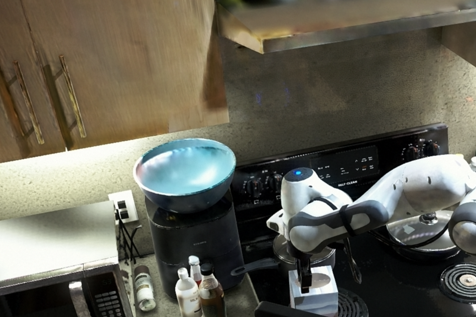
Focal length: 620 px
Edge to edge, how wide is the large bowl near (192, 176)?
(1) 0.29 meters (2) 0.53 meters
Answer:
1
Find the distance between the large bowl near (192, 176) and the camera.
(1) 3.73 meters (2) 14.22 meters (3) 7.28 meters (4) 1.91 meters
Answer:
4
